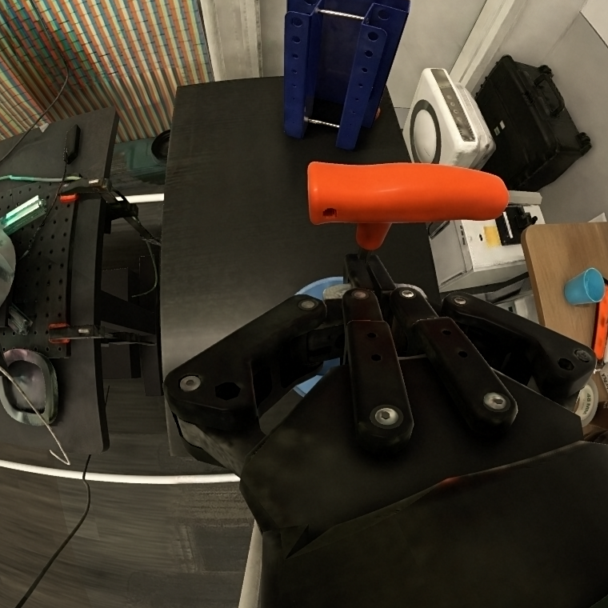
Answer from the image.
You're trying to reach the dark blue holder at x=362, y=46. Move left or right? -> To bring the tool in line with the dark blue holder at x=362, y=46, nudge it right.
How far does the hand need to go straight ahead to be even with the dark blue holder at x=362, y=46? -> Along the tool axis, the dark blue holder at x=362, y=46 sits beyond the tool tip by 7.2 inches.
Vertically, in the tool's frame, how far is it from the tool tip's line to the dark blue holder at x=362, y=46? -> In the gripper's frame, the dark blue holder at x=362, y=46's up/down displacement from the approach line is 5.6 inches up.
